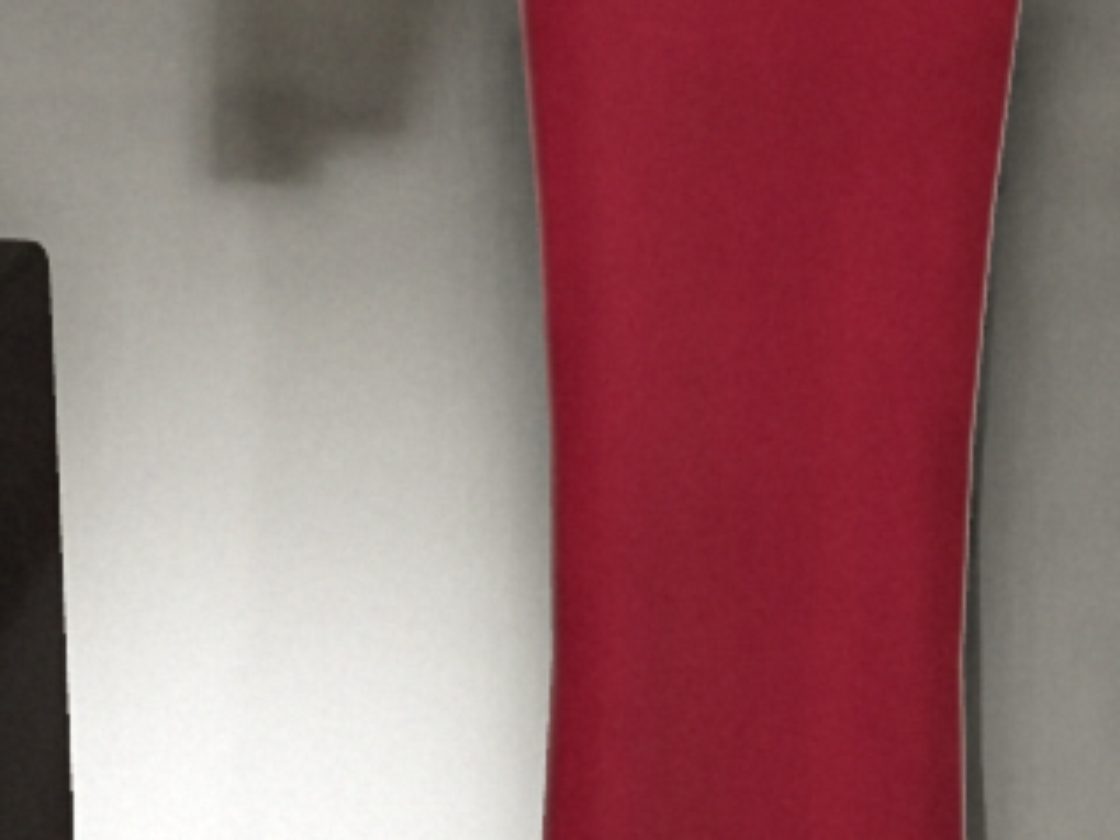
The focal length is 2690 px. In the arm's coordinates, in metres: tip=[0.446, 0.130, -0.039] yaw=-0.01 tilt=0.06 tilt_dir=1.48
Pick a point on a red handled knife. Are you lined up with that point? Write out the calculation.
Red handled knife: pixel (792, 631)
Going straight down, the gripper lands at: (711, 405)
Offset right in the image ~ 0.003 m
Offset up in the image ~ -0.009 m
Image right, in the arm's axes = (cos(yaw), sin(yaw)) = (cos(-0.01), sin(-0.01)) = (1.000, -0.010)
Image up, in the arm's axes = (-sin(yaw), cos(yaw)) = (0.010, 1.000)
Move = offset right * image right + offset up * image up = 0.003 * (1.000, -0.010) + (-0.009) * (0.010, 1.000) = (0.003, -0.009) m
New position = tip + move = (0.446, 0.130) + (0.003, -0.009) = (0.449, 0.121) m
Length of the move = sqrt(0.003**2 + (-0.009)**2) = 0.009 m
Lined up (within 0.02 m)? 0.009 < 0.02, so yes
